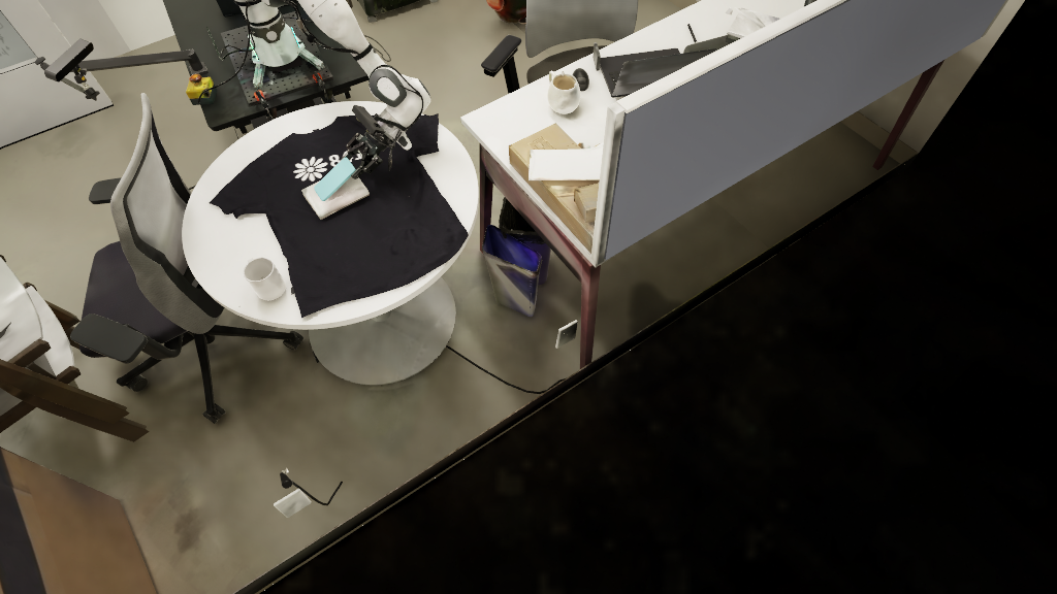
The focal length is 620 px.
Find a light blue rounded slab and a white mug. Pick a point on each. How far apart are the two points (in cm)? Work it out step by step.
Light blue rounded slab: at (323, 192), depth ≈ 189.4 cm
White mug: at (270, 279), depth ≈ 167.4 cm
Offset in the image plane ≈ 28.3 cm
Depth offset = 189.4 - 167.4 = 22.0 cm
Distance = sqrt(offset in the image plane^2 + depth offset^2) = sqrt(28.3^2 + 22.0^2) = 35.8 cm
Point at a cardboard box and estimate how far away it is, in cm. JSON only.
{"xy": [559, 197], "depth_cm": 181.8}
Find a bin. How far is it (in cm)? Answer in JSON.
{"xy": [506, 276], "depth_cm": 234.9}
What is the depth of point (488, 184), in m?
2.280
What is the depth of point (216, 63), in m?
2.303
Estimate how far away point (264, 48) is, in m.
2.147
